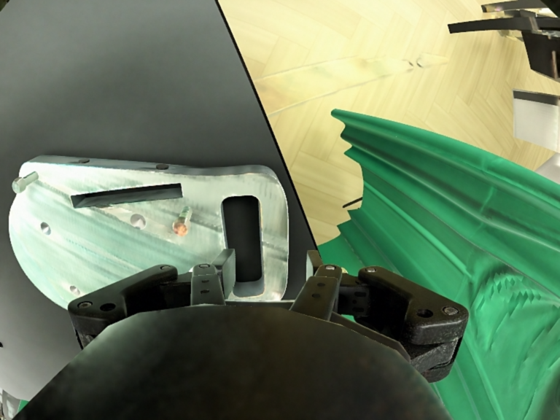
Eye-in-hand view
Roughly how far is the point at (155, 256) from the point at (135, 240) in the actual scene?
approx. 2.0 cm
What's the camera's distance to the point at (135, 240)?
approx. 17.0 cm
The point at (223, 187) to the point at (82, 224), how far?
approx. 12.2 cm
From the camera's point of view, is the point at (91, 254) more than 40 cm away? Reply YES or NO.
NO
